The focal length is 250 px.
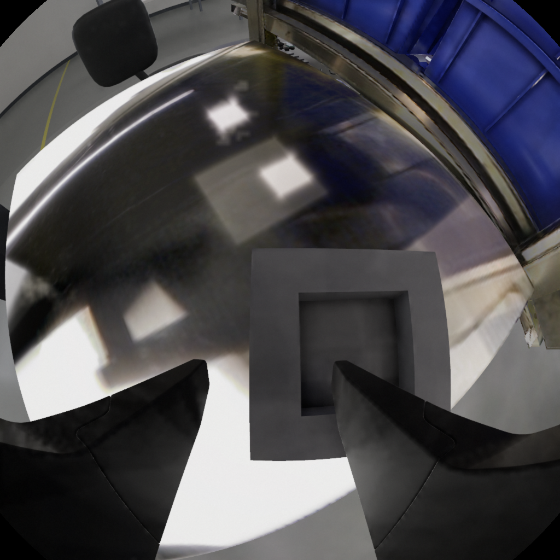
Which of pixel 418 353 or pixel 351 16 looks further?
pixel 351 16

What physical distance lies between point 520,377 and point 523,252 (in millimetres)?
1290

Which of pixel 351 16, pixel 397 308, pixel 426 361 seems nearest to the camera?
pixel 426 361

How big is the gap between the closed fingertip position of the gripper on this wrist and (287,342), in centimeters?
2.3

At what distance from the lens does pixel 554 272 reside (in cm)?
17.1

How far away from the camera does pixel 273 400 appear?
3.54 inches

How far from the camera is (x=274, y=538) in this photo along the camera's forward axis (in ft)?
2.172

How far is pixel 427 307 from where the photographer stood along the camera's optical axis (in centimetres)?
10.0

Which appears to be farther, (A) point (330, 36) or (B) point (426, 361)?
(A) point (330, 36)

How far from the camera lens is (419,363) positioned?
0.093m

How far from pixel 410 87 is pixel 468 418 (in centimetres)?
126.2

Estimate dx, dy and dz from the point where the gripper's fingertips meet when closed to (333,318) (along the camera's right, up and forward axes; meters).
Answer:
(0.028, 0.013, 0.040)

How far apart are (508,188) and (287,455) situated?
0.364 metres

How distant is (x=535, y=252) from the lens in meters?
0.192

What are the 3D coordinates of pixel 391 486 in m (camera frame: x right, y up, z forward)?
(0.021, -0.038, 0.032)

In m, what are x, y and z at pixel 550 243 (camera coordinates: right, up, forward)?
(0.313, 0.043, 0.166)

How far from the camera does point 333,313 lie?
11.6 centimetres

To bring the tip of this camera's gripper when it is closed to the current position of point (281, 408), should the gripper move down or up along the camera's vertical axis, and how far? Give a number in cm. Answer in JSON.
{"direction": "down", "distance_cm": 1.9}

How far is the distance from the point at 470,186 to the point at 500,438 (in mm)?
340

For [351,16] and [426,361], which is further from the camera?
[351,16]

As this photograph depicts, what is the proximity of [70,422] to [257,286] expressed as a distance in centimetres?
8.4

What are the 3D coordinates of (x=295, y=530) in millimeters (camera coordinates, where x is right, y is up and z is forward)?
(65, -1049, 677)

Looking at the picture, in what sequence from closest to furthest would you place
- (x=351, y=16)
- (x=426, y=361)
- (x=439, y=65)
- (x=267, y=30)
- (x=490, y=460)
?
(x=490, y=460) < (x=426, y=361) < (x=439, y=65) < (x=351, y=16) < (x=267, y=30)

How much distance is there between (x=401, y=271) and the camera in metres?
0.105

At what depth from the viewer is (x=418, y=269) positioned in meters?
0.106

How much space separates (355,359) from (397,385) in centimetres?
2.6

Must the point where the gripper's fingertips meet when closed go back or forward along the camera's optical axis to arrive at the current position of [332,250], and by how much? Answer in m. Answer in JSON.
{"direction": "forward", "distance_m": 0.033}
